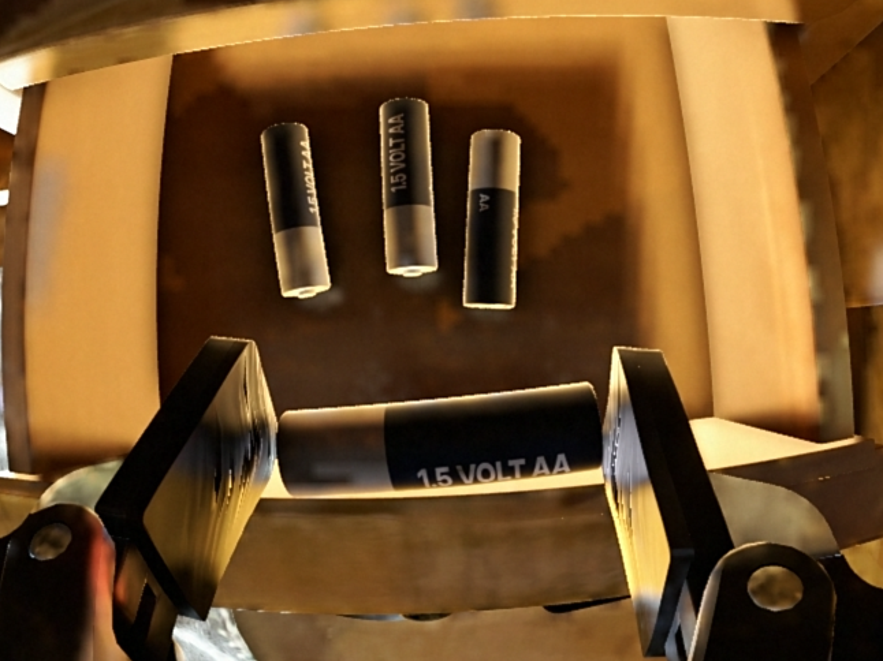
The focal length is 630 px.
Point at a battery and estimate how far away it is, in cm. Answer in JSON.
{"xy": [573, 447], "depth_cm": 8.9}
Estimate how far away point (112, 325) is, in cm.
14.9
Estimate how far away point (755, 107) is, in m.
0.139
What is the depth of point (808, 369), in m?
0.120
